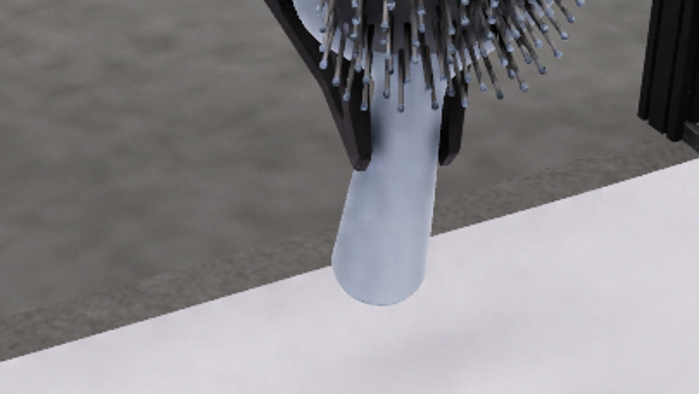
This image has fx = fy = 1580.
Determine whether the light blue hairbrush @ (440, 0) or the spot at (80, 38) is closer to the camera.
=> The light blue hairbrush @ (440, 0).
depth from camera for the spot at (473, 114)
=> About 2.09 m.
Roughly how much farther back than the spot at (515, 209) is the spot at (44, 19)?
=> About 0.41 m.
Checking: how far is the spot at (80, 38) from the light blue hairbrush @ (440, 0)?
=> About 1.91 m.
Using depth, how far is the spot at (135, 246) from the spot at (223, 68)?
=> About 0.44 m.
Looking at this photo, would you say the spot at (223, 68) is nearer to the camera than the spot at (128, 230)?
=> No.
